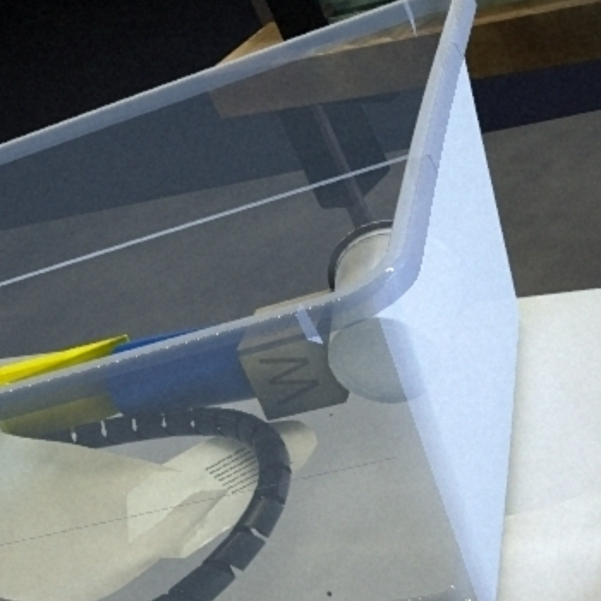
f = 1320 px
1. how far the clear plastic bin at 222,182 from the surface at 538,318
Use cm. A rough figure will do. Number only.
12
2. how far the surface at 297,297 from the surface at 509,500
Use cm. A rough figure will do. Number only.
12
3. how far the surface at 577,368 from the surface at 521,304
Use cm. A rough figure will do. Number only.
5
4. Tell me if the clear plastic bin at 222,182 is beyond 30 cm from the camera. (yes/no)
Yes.
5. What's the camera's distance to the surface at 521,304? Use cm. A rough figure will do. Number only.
48
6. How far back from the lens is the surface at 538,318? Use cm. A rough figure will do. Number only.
46
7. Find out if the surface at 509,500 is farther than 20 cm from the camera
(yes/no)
Yes.
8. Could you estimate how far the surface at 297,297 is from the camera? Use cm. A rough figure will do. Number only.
47
